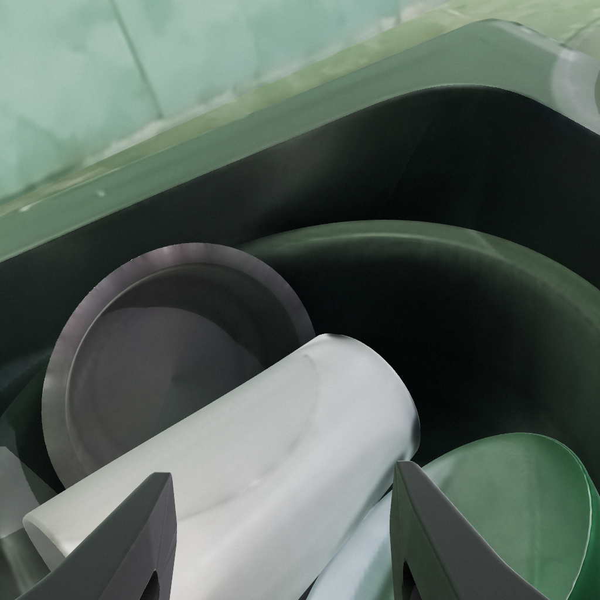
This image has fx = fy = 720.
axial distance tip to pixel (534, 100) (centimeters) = 29.5
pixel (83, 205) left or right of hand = left
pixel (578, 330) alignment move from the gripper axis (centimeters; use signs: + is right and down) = +13.0, +9.0
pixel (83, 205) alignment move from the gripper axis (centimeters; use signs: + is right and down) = -12.7, +7.3
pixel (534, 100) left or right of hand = right
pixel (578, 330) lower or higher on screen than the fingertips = higher
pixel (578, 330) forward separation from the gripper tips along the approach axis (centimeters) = 20.0
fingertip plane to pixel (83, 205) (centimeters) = 30.9
